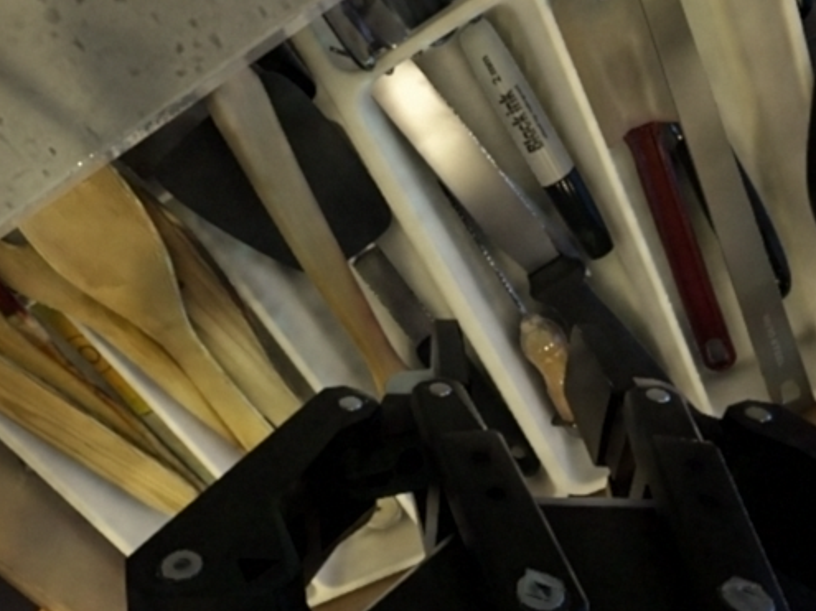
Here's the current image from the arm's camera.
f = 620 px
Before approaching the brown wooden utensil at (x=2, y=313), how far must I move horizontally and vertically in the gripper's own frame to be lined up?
24.3cm left, 4.9cm down

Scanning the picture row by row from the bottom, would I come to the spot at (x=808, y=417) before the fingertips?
yes

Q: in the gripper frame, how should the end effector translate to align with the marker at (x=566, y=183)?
5.4cm right, 1.2cm up

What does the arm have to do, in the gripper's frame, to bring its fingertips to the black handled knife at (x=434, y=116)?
1.6cm left, 4.5cm up, 17.8cm forward

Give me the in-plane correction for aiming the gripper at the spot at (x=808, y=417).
20.1cm right, 11.3cm down

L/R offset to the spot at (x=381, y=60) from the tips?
4.0cm left

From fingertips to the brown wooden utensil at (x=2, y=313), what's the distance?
28.9cm

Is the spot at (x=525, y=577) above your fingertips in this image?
no

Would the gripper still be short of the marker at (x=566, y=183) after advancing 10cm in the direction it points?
yes

